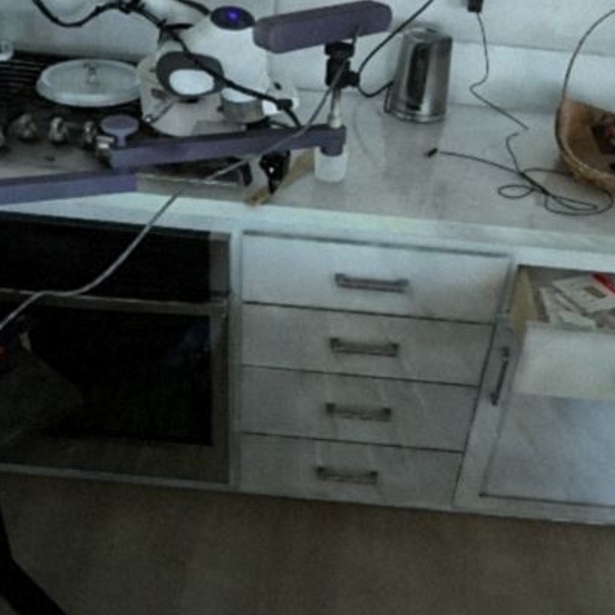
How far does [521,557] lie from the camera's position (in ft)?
6.640

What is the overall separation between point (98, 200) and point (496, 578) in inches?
51.79

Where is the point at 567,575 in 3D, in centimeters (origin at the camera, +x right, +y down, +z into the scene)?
(66.4, 68.4, 198.3)

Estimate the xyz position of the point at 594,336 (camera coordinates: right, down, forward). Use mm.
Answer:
(504, 50, 1378)

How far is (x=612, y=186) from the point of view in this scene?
5.397 feet

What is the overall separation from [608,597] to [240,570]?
0.919 meters

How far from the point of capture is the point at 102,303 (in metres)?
1.635

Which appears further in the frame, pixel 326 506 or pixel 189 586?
pixel 326 506

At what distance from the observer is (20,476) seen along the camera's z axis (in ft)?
7.097

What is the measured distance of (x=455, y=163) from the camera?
1.727 m

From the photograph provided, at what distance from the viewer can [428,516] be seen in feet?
6.948

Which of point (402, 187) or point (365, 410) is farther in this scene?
point (365, 410)

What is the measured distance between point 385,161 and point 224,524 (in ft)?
3.347

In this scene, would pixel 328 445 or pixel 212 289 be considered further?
pixel 328 445

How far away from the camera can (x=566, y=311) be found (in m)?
1.508

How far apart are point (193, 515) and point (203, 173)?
949mm

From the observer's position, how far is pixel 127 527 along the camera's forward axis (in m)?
2.042

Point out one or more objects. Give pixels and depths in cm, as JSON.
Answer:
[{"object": "wicker basket", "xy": [569, 122], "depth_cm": 179.0}]
